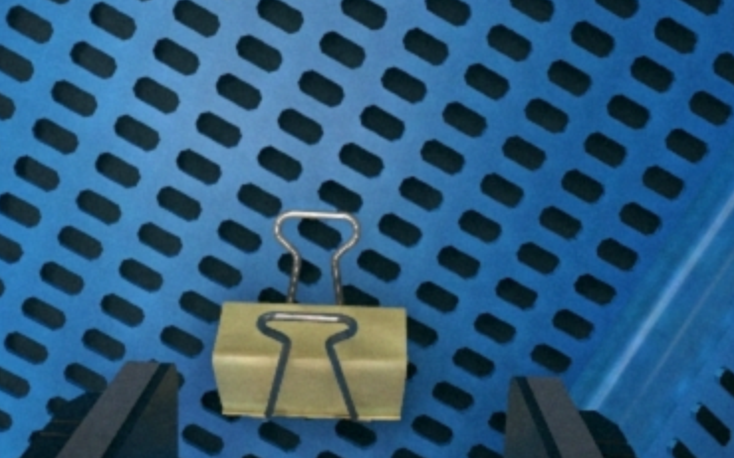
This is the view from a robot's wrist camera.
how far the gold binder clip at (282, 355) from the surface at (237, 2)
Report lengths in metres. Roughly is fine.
Approximately 0.06m.
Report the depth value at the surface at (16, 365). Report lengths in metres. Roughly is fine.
Approximately 0.18m.
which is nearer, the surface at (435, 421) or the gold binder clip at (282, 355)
The gold binder clip at (282, 355).
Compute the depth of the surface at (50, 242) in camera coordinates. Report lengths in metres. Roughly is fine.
Approximately 0.18m.
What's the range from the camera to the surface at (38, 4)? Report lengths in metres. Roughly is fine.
Approximately 0.17m.
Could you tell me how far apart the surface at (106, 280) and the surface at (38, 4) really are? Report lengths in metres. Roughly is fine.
Approximately 0.05m.
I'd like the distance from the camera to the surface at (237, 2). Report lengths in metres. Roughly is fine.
Approximately 0.17m.
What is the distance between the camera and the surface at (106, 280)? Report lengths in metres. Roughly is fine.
Approximately 0.18m.
